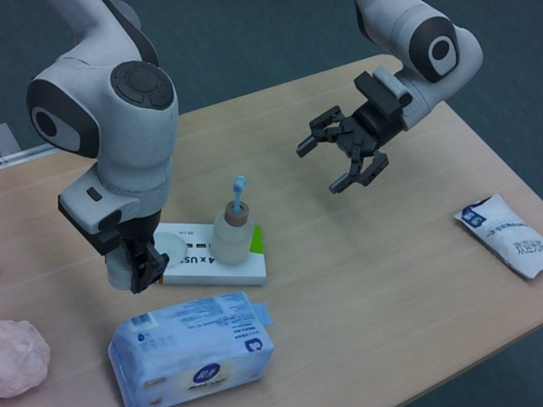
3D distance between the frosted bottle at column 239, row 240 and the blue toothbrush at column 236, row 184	0.4 feet
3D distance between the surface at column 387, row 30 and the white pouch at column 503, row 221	1.4 feet
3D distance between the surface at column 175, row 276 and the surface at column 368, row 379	1.1 feet
